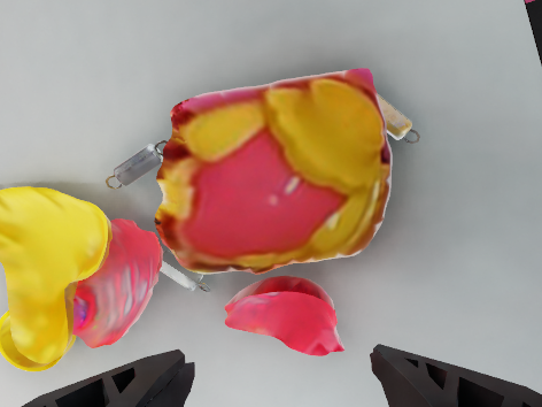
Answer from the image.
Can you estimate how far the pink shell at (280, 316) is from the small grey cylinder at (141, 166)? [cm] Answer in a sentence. The distance separating the small grey cylinder at (141, 166) and the pink shell at (280, 316) is roughly 7.0 cm.
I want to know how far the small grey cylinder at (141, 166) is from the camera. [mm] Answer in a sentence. The small grey cylinder at (141, 166) lies at roughly 155 mm from the camera.
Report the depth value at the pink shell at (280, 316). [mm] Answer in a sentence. The pink shell at (280, 316) lies at roughly 167 mm from the camera.
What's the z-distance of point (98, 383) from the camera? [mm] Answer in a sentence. Along the camera's viewing axis, point (98, 383) is 99 mm out.
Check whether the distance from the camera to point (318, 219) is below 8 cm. no
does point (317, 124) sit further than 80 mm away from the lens yes
